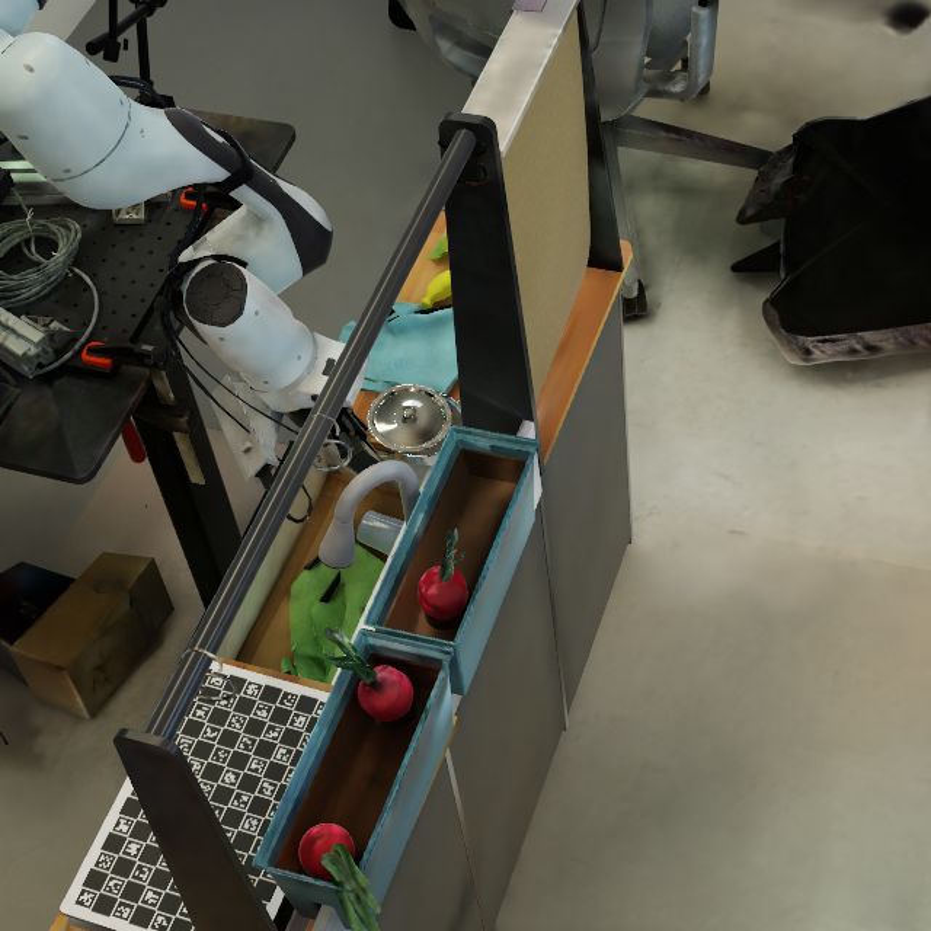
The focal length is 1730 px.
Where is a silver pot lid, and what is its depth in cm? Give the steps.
Position in the image: (405, 422)
Edges: (366, 418), (452, 418)
Size in the image = 452 − 366 = 86 px
Physical size ≈ 10.0 cm
Distance = focal length × physical size / size in the image = 1730 × 10.0 / 86 = 201.2 cm
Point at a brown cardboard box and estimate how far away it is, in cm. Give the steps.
Position in the image: (125, 597)
Edges: (36, 698), (157, 567)
Size in the image = √((157 − 36)² + (698 − 567)²) = 178 px
Physical size ≈ 25.9 cm
Distance = focal length × physical size / size in the image = 1730 × 25.9 / 178 = 251.7 cm
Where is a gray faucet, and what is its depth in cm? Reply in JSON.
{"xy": [332, 549], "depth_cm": 175.4}
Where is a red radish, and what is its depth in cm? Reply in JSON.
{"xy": [376, 694], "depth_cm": 162.2}
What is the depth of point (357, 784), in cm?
163.1
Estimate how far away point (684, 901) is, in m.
2.244
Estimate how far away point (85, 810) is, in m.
2.419
